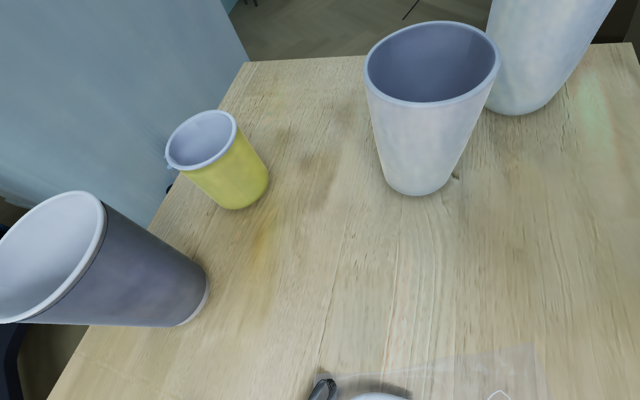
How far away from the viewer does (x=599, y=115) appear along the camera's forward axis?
0.274 metres

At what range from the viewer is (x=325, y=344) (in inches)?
9.16

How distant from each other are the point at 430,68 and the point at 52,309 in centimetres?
30.4

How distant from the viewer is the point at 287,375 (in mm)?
228

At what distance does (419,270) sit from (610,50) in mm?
334

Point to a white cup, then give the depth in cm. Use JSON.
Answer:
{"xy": [429, 99], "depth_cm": 25.4}

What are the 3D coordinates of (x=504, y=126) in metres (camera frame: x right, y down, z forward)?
(0.193, -0.077, 0.293)

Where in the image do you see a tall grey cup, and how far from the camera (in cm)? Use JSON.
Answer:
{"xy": [57, 259], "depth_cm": 21.3}

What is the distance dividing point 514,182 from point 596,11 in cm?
13.5

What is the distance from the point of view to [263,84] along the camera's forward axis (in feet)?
1.423

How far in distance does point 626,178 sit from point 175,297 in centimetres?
39.7

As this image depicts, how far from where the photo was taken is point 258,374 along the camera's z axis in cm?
23.4

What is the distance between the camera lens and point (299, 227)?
11.52 inches

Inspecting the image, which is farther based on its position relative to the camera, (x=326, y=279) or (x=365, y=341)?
(x=326, y=279)

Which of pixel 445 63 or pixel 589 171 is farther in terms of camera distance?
pixel 589 171

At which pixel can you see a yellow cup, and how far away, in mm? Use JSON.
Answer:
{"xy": [206, 147], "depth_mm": 317}

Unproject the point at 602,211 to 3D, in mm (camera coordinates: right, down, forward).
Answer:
(235, 10, 232)

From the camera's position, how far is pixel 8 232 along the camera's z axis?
188 mm

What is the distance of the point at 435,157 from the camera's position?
0.693 feet

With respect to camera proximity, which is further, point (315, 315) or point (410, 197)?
point (410, 197)
